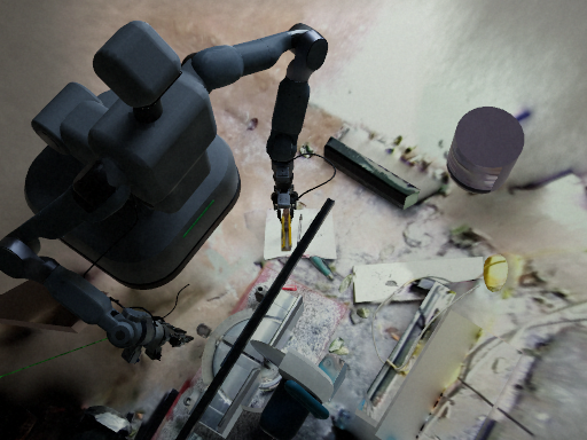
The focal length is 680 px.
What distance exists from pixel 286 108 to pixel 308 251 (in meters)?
0.537

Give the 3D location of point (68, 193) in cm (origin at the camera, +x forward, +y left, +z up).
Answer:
(167.4, 55.3, 6.6)

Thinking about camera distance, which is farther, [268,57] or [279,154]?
[279,154]

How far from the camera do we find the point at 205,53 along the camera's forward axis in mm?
1765

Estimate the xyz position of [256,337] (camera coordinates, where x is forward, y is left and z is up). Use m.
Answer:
(2.150, 0.117, -0.371)

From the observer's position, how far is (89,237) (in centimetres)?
214.8

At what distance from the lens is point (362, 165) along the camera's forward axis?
2395 mm

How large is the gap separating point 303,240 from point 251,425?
0.608 metres

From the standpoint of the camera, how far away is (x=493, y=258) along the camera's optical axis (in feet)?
7.611

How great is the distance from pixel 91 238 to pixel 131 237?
0.426 ft

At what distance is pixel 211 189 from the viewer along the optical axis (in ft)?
7.270

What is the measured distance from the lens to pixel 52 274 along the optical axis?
1.818 meters

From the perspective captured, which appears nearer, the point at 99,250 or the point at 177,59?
the point at 177,59

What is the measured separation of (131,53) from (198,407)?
3.608ft

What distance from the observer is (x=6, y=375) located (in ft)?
7.256

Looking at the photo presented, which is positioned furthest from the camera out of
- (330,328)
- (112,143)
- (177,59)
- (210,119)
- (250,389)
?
(330,328)

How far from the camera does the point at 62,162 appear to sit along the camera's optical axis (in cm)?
225.5
